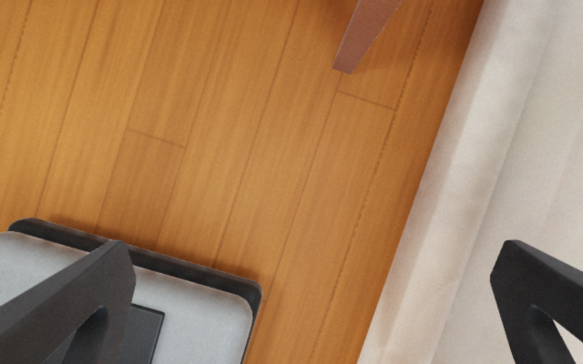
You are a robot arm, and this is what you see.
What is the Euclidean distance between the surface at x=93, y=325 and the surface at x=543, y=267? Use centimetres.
9.3
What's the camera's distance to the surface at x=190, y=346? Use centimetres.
61.6
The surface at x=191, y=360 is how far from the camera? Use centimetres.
61.7
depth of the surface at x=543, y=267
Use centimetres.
7.6
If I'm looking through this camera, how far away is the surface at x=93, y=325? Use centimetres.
8.1
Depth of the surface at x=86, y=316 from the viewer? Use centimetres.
7.3
